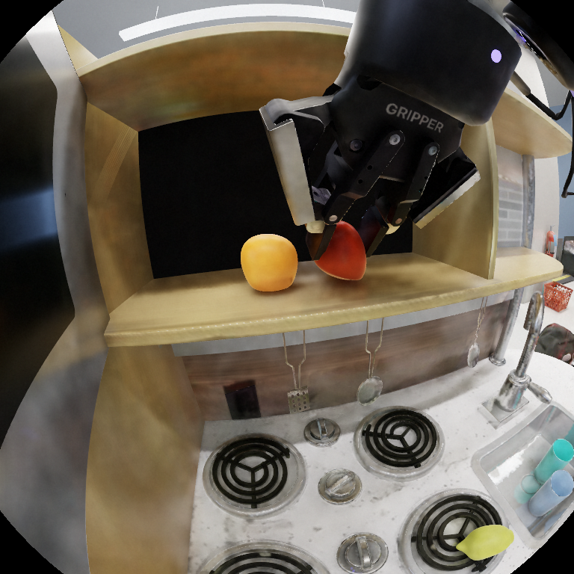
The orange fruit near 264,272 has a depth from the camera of 6.3 in.
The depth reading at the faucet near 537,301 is 9.0 in.
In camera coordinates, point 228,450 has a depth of 11.0 in.
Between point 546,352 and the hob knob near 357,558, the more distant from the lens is point 546,352.
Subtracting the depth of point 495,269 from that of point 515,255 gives 2.2 in.
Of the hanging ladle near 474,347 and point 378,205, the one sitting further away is the hanging ladle near 474,347.
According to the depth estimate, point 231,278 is 8.8 in from the camera.
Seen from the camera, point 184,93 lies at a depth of 5.8 in.
